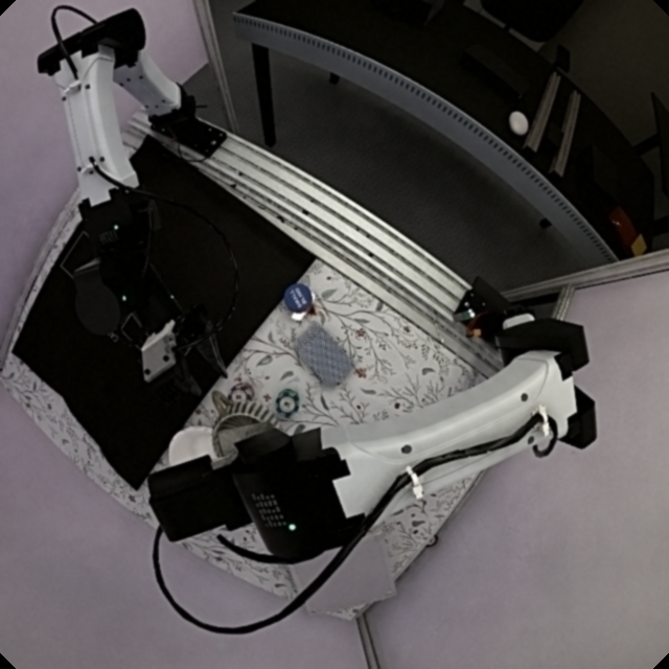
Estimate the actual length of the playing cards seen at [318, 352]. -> Approximately 3.5 in
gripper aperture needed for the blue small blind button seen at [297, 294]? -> Approximately 2.0 in
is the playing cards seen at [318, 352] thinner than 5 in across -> Yes
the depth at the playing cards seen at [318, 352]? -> Approximately 22.7 in
